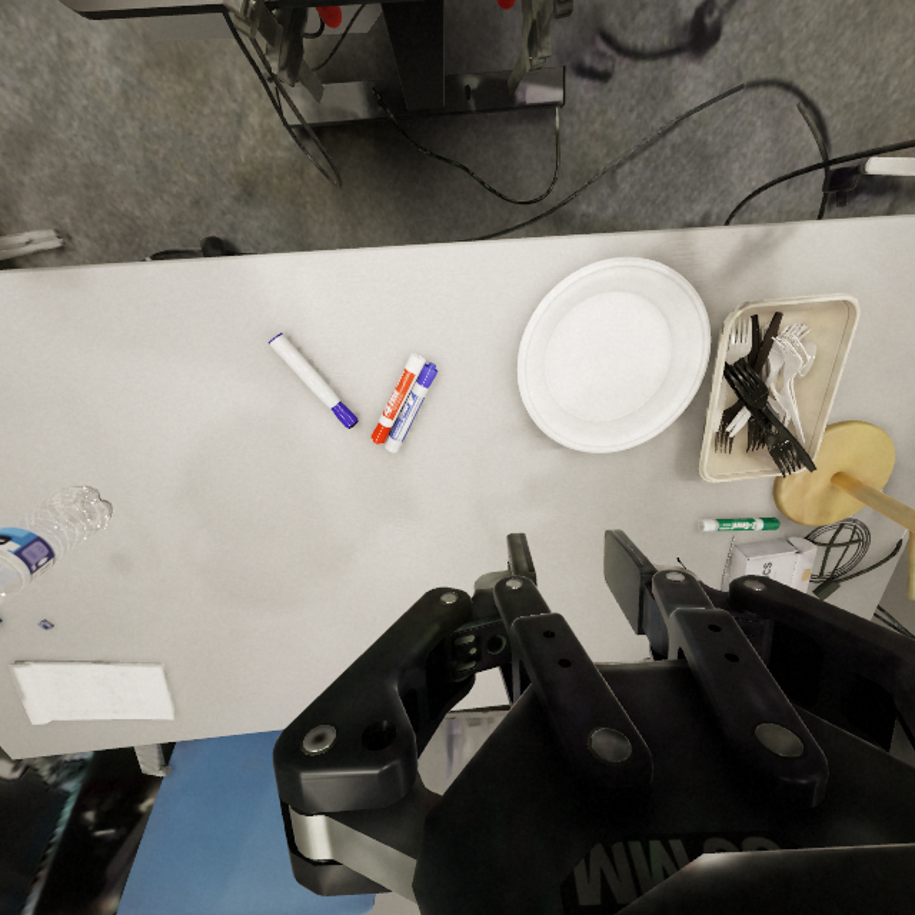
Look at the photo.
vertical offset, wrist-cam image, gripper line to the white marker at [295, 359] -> up by 77 mm
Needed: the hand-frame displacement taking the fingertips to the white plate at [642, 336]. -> right by 160 mm; up by 103 mm; forward by 371 mm
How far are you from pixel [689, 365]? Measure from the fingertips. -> roughly 428 mm
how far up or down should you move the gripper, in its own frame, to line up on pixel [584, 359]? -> up by 77 mm
